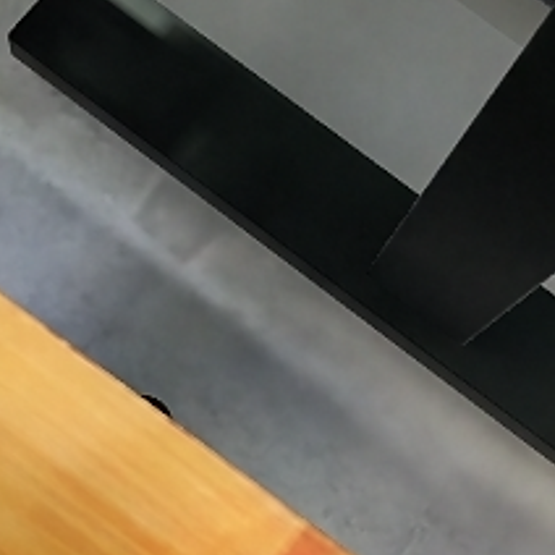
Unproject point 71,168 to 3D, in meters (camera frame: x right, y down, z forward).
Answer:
(-0.145, -0.077, 0.793)

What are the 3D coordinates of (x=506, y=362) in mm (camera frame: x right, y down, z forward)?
(148, 57, 753)

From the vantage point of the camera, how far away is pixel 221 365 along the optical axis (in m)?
0.766

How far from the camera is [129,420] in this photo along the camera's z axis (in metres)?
0.178

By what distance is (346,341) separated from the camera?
2.566 ft

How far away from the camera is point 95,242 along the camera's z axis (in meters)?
0.780

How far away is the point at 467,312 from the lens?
27.75 inches

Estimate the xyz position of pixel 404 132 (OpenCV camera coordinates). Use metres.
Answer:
(0.088, -0.101, 0.831)

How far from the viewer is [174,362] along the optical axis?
2.502ft

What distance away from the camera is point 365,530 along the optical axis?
29.39 inches

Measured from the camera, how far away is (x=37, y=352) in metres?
0.179

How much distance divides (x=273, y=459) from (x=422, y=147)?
248 millimetres

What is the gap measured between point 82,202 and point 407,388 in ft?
0.849

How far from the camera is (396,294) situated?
75.3 centimetres

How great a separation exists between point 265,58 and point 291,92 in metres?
0.032
